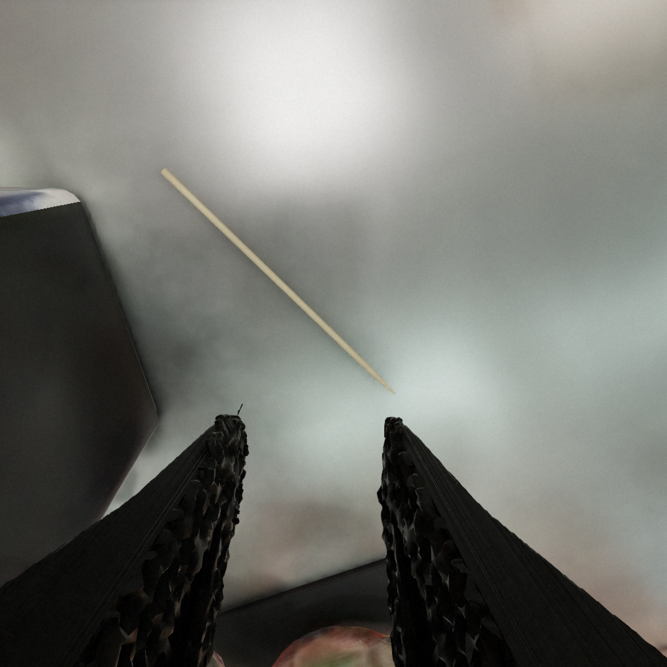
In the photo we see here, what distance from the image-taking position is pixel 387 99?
0.180 meters

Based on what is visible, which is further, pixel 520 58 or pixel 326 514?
pixel 326 514

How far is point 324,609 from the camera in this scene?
0.278m

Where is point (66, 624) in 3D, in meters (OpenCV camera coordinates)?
(-0.024, 0.026, 0.040)

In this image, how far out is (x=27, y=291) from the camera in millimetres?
138

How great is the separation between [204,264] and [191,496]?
0.152m

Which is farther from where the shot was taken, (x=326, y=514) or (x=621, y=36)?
(x=326, y=514)

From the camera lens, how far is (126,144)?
179 millimetres

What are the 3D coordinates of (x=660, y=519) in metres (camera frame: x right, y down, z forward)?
(0.207, 0.118, 0.279)

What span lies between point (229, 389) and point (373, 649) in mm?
159

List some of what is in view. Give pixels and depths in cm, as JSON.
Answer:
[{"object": "thin wooden stick", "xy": [277, 280], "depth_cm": 20.1}]

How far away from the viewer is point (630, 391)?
24.1 cm

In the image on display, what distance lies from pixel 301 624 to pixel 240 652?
4.6 centimetres

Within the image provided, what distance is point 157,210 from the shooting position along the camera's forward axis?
0.189 m

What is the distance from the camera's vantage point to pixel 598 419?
0.809ft

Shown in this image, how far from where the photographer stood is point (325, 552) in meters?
0.268

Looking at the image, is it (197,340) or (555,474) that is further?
(555,474)

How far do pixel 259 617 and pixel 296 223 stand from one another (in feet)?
0.799
